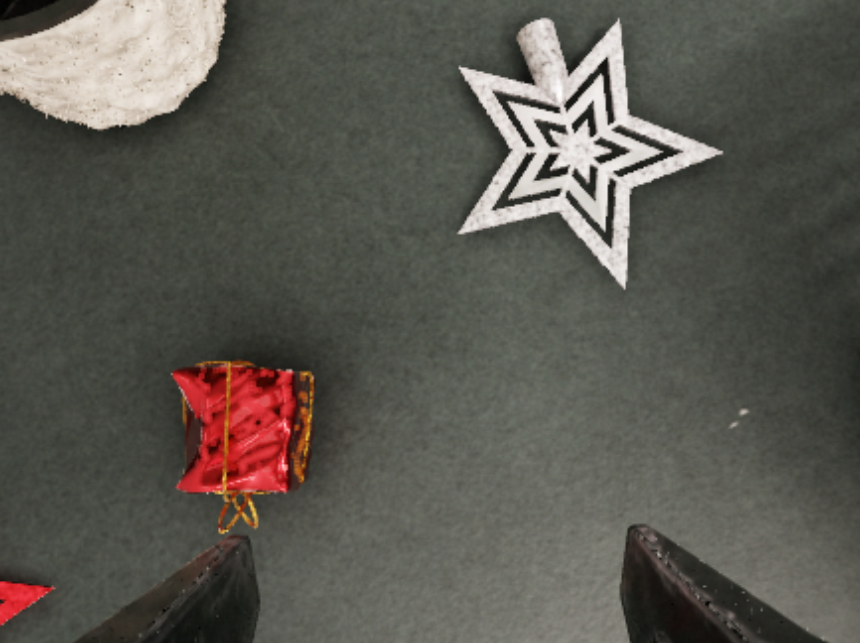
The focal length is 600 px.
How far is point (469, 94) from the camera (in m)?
0.216
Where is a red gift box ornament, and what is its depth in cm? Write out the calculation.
Pixel: (233, 399)
Edges: (185, 447), (313, 447)
Size in the image = 313 - 185 = 128 px
Physical size ≈ 3.6 cm
Depth = focal length × physical size / size in the image = 600 × 3.6 / 128 = 16.9 cm
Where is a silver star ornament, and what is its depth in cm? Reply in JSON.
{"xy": [574, 155], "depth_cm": 20.6}
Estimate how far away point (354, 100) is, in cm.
21.6
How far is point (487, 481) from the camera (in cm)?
19.5
